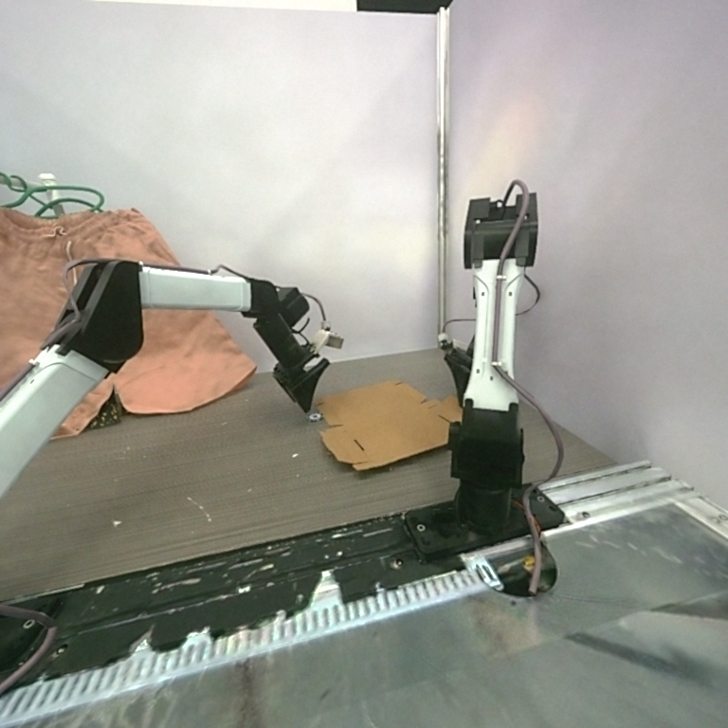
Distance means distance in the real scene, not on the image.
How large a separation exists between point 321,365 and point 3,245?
66.6 cm

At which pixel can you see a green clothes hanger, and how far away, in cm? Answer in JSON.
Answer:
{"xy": [37, 190], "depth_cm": 67.8}

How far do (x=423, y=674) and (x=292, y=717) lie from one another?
0.113 m

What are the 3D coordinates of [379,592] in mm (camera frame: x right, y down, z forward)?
(17, 249, 371)

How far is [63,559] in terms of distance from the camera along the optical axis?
45.1 centimetres

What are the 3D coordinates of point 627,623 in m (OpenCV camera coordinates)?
(0.251, 0.246, 0.324)

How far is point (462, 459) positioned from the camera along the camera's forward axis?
1.406 feet

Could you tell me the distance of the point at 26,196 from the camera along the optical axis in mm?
668

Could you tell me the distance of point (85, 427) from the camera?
2.627ft

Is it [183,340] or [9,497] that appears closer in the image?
[9,497]

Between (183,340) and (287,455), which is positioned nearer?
(287,455)

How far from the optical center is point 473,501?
1.356ft

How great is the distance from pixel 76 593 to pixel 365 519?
353mm

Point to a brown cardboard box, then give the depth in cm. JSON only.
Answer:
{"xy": [370, 422], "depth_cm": 73.1}

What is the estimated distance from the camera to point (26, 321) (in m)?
0.741

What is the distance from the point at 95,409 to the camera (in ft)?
2.704

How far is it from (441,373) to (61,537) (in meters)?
0.835

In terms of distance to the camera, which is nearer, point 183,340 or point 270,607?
point 270,607

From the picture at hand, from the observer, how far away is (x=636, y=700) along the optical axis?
271 mm
